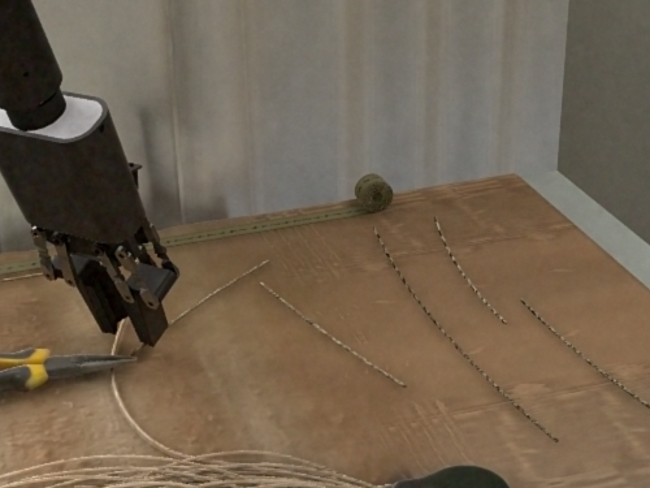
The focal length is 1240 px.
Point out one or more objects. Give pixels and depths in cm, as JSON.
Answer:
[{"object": "green measuring tape", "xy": [371, 198], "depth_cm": 113.7}]

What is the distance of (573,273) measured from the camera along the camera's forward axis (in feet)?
3.410

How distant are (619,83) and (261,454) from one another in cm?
76.1

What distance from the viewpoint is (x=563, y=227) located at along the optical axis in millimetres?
1115

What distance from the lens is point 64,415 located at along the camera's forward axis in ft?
2.857

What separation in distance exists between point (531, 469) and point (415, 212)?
381mm

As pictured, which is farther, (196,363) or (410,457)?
(196,363)

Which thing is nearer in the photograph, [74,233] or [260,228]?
[74,233]

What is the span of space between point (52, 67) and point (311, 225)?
1.377 feet

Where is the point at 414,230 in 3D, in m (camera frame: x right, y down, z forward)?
(0.079, -0.012, 1.115)

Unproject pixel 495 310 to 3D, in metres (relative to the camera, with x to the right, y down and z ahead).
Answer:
(0.134, 0.052, 0.990)

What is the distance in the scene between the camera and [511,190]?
1.184m

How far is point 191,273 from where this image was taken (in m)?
1.052

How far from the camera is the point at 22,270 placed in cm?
106.0

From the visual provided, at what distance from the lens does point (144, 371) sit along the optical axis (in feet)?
3.017

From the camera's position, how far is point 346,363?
92.5cm

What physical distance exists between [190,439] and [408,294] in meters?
0.250

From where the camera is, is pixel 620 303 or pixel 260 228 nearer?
pixel 620 303
